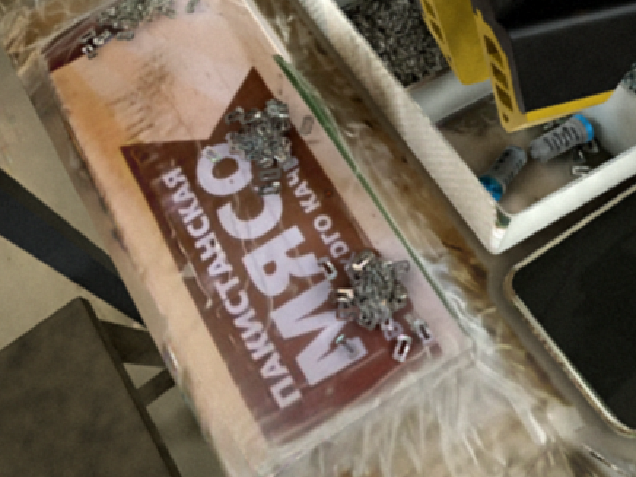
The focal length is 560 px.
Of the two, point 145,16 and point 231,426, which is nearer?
point 231,426

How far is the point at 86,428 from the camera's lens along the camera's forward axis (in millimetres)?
619

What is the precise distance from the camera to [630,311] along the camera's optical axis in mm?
249

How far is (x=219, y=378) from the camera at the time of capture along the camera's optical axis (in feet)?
0.904

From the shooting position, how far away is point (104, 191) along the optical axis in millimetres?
329

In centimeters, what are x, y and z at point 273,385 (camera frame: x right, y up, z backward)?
(-2.1, -7.0, -26.7)

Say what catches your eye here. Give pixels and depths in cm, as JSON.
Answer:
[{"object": "flat printed rectangle", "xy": [231, 321], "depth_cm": 28.0}, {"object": "blue capped grey cylinder", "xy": [575, 130], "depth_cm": 27.9}, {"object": "black rounded rectangular block", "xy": [607, 292], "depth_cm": 25.3}]

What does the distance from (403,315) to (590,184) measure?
10.6cm

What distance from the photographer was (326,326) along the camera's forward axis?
10.62 inches

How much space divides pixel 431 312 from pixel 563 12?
0.473 feet

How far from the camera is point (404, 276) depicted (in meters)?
0.271

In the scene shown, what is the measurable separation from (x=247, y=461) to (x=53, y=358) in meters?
0.472

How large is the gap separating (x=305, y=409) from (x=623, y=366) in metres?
0.142

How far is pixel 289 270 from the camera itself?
0.925ft

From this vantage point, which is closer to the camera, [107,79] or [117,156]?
[117,156]

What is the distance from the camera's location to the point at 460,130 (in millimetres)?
304

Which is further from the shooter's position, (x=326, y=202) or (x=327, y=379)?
(x=326, y=202)

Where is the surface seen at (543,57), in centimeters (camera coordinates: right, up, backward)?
(7.2, 5.8, -17.3)
